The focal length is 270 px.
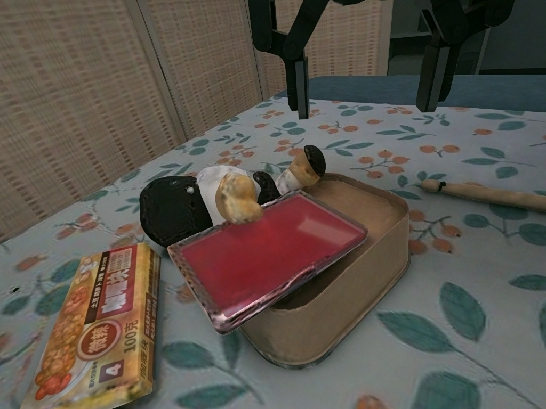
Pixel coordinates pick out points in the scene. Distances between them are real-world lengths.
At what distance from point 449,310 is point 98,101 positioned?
681 millimetres

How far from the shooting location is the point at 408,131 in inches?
18.29

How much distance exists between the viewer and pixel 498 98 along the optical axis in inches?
20.53

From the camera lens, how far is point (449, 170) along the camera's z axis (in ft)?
1.166

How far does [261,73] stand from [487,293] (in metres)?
1.066

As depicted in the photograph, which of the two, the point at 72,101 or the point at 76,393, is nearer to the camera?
the point at 76,393

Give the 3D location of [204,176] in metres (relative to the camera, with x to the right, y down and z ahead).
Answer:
(-0.070, -0.029, 0.282)

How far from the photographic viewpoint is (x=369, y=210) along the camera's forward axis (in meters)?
0.239

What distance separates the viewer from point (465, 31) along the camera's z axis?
149mm

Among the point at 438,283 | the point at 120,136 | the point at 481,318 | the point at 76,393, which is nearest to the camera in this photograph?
the point at 76,393

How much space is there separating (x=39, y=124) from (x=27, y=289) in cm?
34.7

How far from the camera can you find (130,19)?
23.25 inches

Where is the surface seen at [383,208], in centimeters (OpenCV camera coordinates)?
(9.6, 0.3, 23.9)

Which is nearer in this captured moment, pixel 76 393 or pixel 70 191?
pixel 76 393

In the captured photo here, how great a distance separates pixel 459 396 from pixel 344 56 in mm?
970

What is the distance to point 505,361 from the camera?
0.578 feet

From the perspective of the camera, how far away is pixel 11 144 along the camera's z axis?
1.540 feet
